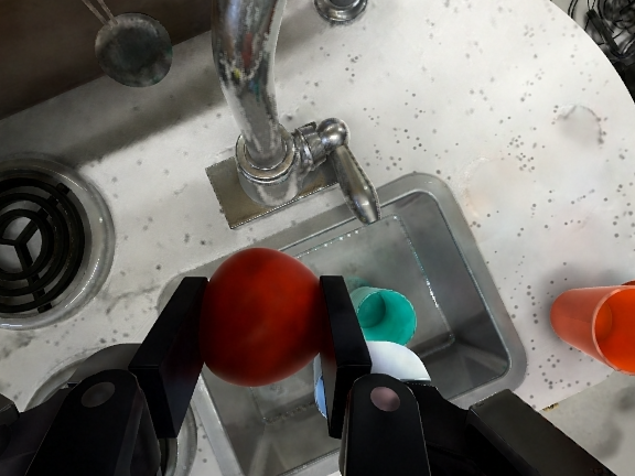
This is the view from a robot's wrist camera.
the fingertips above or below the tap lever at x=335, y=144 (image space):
Below
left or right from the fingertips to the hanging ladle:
Left
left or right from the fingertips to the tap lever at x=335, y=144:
Right
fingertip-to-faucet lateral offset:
Left: 0.6 centimeters
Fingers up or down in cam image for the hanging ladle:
Up
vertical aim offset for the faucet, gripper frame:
Up: 7.7 centimeters
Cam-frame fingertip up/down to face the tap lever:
Up
